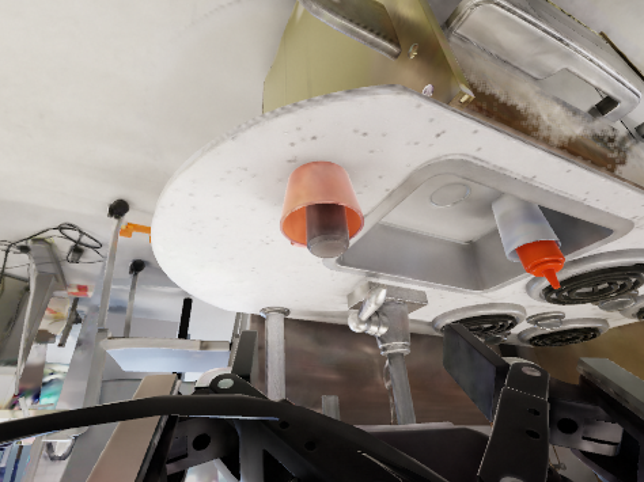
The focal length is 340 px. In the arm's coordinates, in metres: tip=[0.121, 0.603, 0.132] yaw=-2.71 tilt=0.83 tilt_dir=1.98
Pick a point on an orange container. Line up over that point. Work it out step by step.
Orange container: at (313, 182)
Going straight down, the gripper lands at: (332, 201)
Error right in the picture: about -0.011 m
Error up in the picture: about -0.003 m
Picture right, in the arm's axes = (cos(yaw), sin(yaw)) = (cos(-2.71), sin(-2.71)) = (-0.908, -0.418)
Picture up, in the arm's axes = (-sin(yaw), cos(yaw)) = (0.418, -0.908)
Move = error right * picture right + error up * picture up = -0.011 * (-0.908, -0.418) + (-0.003) * (0.418, -0.908) = (0.009, 0.007) m
Goal = tip + move = (0.121, 0.603) + (0.009, 0.007) = (0.130, 0.610) m
Length of the move = sqrt(0.009^2 + 0.007^2) = 0.011 m
Lined up before moving (within 0.02 m)? 0.011 < 0.02, so yes
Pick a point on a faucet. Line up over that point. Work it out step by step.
Faucet: at (402, 388)
Going straight down, the gripper lands at: (332, 201)
Error right in the picture: about 0.098 m
Error up in the picture: about -0.240 m
Picture right, in the arm's axes = (cos(yaw), sin(yaw)) = (cos(-2.71), sin(-2.71)) = (-0.908, -0.418)
Picture up, in the arm's axes = (-sin(yaw), cos(yaw)) = (0.418, -0.908)
Move = error right * picture right + error up * picture up = 0.098 * (-0.908, -0.418) + (-0.240) * (0.418, -0.908) = (-0.189, 0.177) m
Goal = tip + move = (0.121, 0.603) + (-0.189, 0.177) = (-0.068, 0.780) m
Length of the move = sqrt((-0.189)^2 + 0.177^2) = 0.259 m
Lined up before moving (within 0.02 m)? 0.259 >= 0.02, so no
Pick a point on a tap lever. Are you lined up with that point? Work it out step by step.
Tap lever: at (379, 292)
Going straight down, the gripper lands at: (332, 201)
Error right in the picture: about 0.071 m
Error up in the picture: about -0.178 m
Picture right, in the arm's axes = (cos(yaw), sin(yaw)) = (cos(-2.71), sin(-2.71)) = (-0.908, -0.418)
Picture up, in the arm's axes = (-sin(yaw), cos(yaw)) = (0.418, -0.908)
Move = error right * picture right + error up * picture up = 0.071 * (-0.908, -0.418) + (-0.178) * (0.418, -0.908) = (-0.139, 0.132) m
Goal = tip + move = (0.121, 0.603) + (-0.139, 0.132) = (-0.018, 0.735) m
Length of the move = sqrt((-0.139)^2 + 0.132^2) = 0.192 m
Lined up (within 0.02 m)? 0.192 >= 0.02, so no
